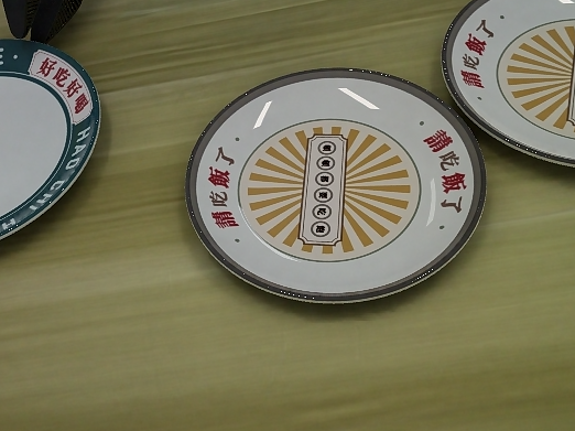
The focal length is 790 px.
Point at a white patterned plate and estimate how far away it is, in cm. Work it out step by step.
Position in the image: (353, 170)
Edge pixels: (185, 185), (486, 185)
Apparent size = 486 − 185 = 301 px
Real size ≈ 17.8 cm
Distance = focal length × real size / apparent size = 790 × 17.8 / 301 = 46.7 cm
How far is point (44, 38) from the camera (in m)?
0.608
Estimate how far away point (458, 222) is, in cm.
44.7
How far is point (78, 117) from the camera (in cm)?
55.7
